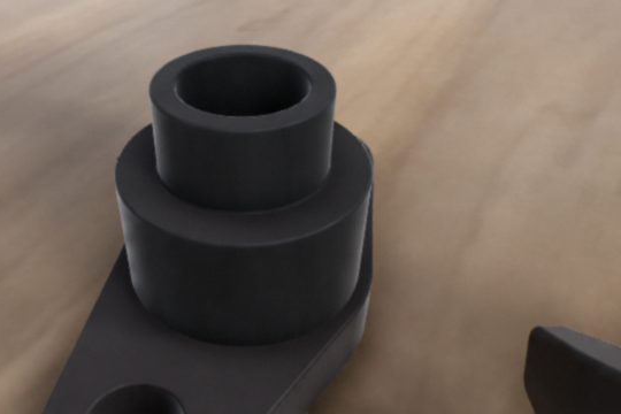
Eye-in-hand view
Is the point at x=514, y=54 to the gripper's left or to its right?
right
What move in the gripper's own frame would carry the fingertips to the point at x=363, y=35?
right: 0.045 meters / up: 0.046 meters / forward: 0.165 meters
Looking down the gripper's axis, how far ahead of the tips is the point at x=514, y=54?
0.148 meters
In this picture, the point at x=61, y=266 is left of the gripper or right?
left
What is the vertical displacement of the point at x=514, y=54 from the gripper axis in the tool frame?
up: 0.040 meters
